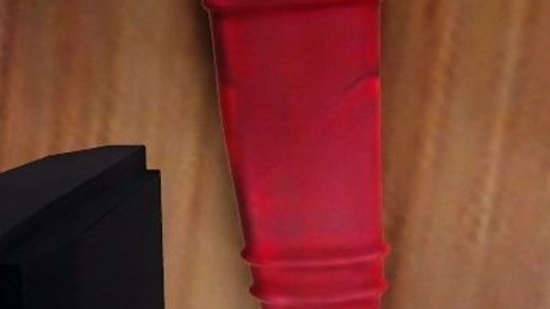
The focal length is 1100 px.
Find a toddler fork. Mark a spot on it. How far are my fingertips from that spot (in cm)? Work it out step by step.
Where the fingertips would meet: pixel (389, 256), depth ≈ 12.2 cm
Toddler fork: pixel (307, 203), depth ≈ 14.2 cm
Ahead = object depth - fingertip depth = 14.2 - 12.2 = 2.0 cm
Right of the fingertips ≈ -1.1 cm
Down from the fingertips ≈ -0.3 cm
Distance = √(ahead² + right² + down²) = √(2.0² + (-1.1)² + (-0.3)²) = 2.3 cm
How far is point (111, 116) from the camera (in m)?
0.158
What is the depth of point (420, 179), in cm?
15.6
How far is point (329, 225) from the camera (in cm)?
14.3
